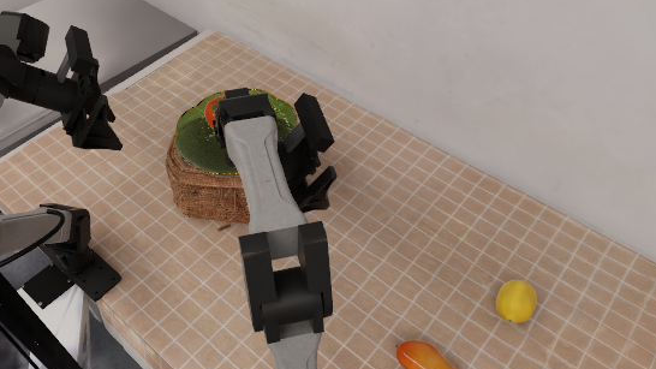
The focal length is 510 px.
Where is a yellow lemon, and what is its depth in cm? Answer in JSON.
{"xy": [522, 295], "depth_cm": 90.2}
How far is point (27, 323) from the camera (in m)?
0.572
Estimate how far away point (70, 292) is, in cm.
100.1
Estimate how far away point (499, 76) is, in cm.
102.3
